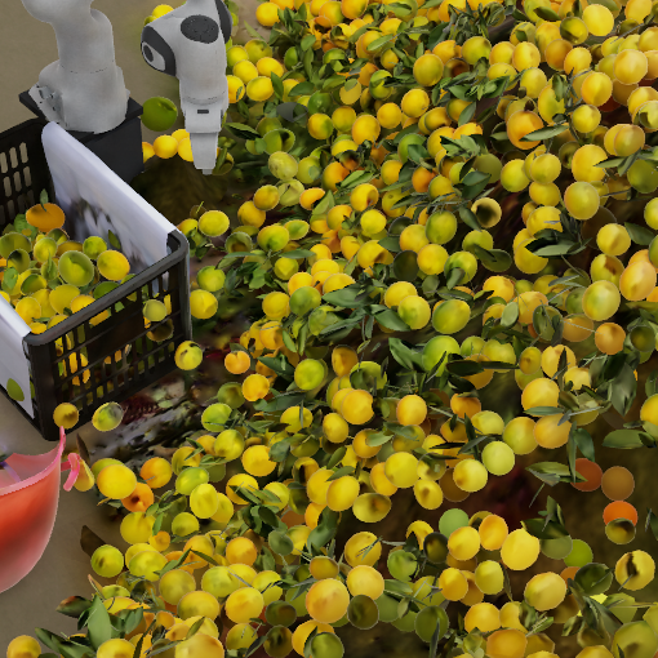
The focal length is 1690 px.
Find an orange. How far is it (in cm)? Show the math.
Location: (53, 216)
Endpoints: (14, 223), (55, 204)
Size in pixels = sqrt((55 - 14)^2 + (223 - 204)^2) = 45 px
True size ≈ 9.0 cm
Depth = focal length * true size / size in pixels = 1690 * 9.0 / 45 = 338.0 cm
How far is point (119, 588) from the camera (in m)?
2.789
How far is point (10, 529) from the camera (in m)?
2.710
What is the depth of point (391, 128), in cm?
348.6
